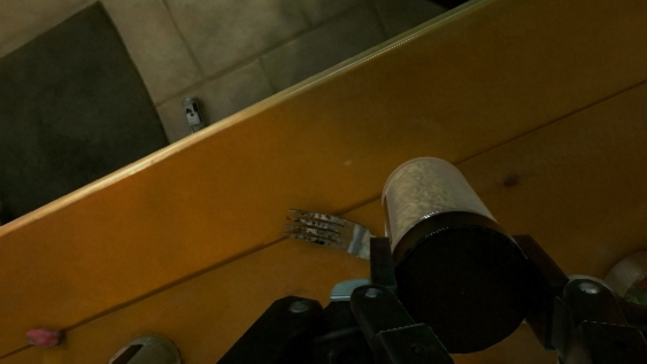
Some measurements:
> Along the gripper's forward direction, how far do the fingertips have left to the fork @ (359, 241)?
Options: 5.1 inches | 8.2 inches
5.1 inches
> From the tips of the fingers, how far forward along the approach axis is the red jelly sweet @ (48, 337)?
Options: 3.6 inches | 8.3 inches | 5.4 inches | 2.3 inches
5.4 inches
> What is the up/down distance the TCP must travel in the tool frame to align with the red jelly sweet @ (48, 337)?
Options: up: 5.0 inches | down: 5.0 inches
down: 5.0 inches
> Tell me the sideways distance I'd have to cover to line up with the red jelly sweet @ (48, 337).
Options: left: 10.1 inches | right: 10.1 inches
left: 10.1 inches
> Looking at the image, how far left or right of the fingertips is the fork @ (359, 241)?
Options: right: 1.4 inches | left: 1.4 inches
left: 1.4 inches
